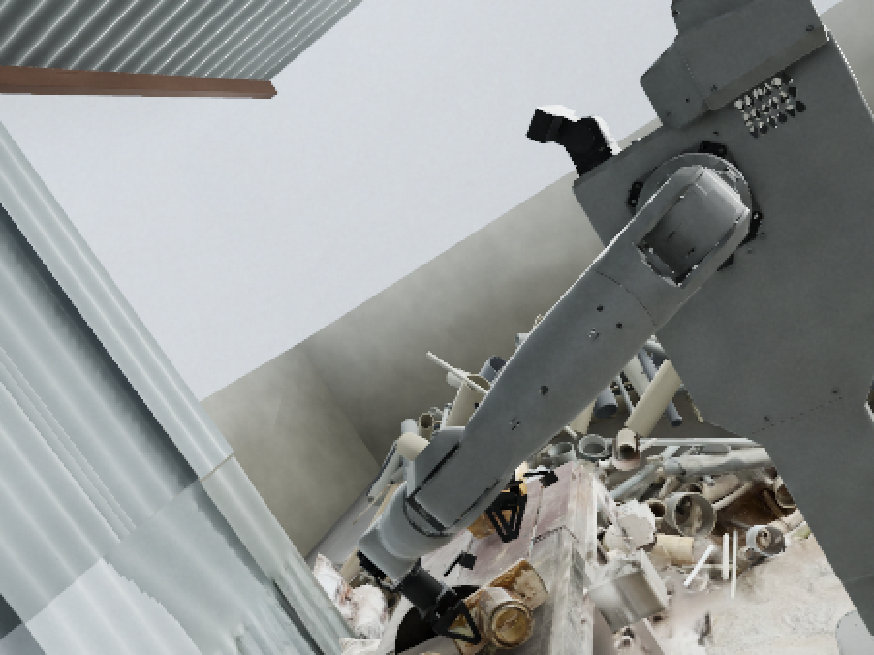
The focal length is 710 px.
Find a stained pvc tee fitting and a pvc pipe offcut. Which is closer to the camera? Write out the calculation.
Stained pvc tee fitting: at (506, 624), depth ≈ 125.8 cm
Pvc pipe offcut: at (700, 512), depth ≈ 266.2 cm
Compare the depths: 125.8 < 266.2
Closer: stained pvc tee fitting
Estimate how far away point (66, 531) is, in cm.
151.6
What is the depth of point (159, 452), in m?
2.00
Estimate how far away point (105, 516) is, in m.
1.69
